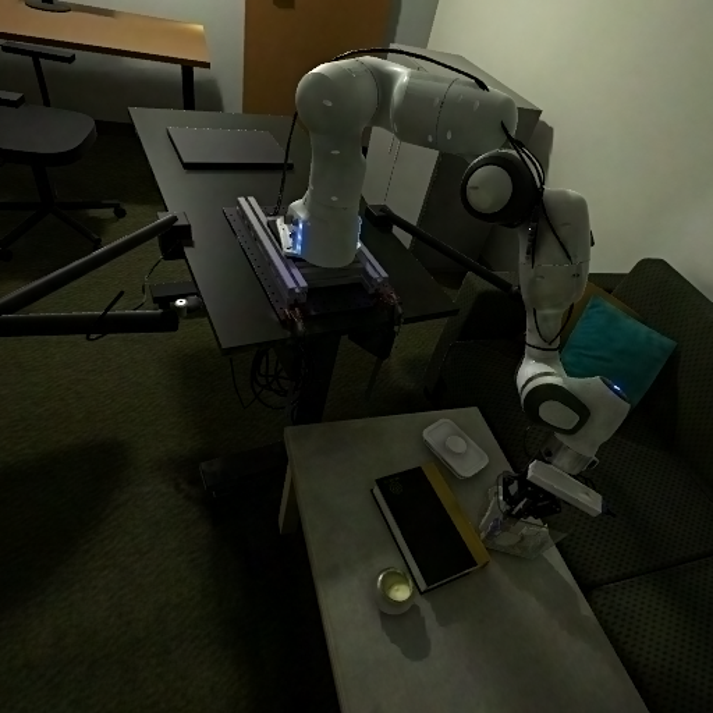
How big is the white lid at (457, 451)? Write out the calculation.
Real size: about 16.0 cm
Opposite edges: (431, 424), (477, 471)
Apparent size = sqrt((477 - 431)^2 + (471 - 424)^2) = 66 px
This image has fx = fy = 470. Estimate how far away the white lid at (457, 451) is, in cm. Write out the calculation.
Distance from the camera = focal length * real size / apparent size = 470 * 16.0 / 66 = 113.9 cm
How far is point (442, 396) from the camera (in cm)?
181.2
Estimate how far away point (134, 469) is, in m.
1.47
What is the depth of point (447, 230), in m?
2.46
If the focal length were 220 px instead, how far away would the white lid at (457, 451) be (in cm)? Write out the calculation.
Distance from the camera = focal length * real size / apparent size = 220 * 16.0 / 66 = 53.3 cm
